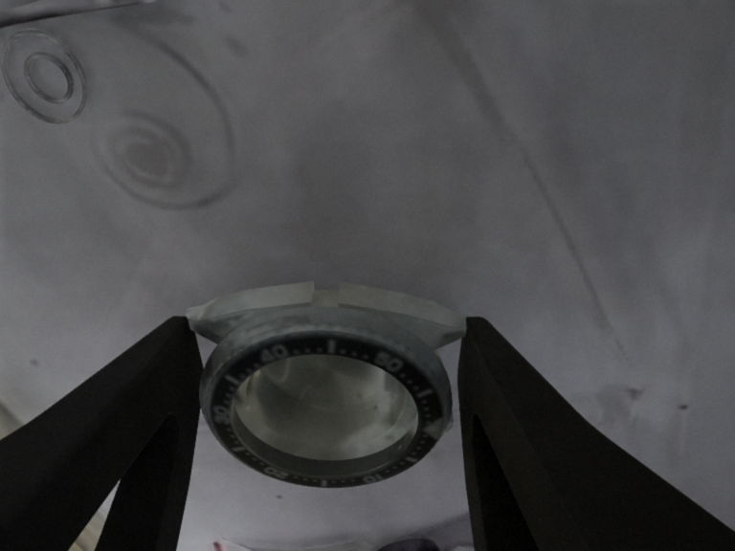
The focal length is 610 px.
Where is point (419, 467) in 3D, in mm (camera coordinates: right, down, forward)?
(13, 49, 157)

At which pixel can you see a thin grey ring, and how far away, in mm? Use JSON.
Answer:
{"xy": [57, 40], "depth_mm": 90}

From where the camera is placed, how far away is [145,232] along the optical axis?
0.370 ft

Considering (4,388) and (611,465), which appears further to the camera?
(4,388)

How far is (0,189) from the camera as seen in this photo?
4.21 inches

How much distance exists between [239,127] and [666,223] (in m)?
0.079

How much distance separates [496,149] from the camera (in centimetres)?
10.4

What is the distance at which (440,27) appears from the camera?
92 mm

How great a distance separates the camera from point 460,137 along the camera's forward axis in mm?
102

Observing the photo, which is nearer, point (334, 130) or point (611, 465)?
point (611, 465)

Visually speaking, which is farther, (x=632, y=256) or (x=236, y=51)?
(x=632, y=256)

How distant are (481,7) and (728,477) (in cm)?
14.2

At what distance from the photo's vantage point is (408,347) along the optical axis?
0.281ft

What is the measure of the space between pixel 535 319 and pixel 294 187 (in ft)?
0.188

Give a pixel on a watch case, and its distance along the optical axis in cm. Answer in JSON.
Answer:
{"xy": [295, 373], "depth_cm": 10.2}

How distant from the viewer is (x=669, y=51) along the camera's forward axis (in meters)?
0.094

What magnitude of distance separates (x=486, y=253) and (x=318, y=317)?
46mm

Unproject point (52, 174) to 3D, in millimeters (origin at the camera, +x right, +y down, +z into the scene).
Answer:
(-54, -17, 105)

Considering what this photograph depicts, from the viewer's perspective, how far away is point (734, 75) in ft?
0.317
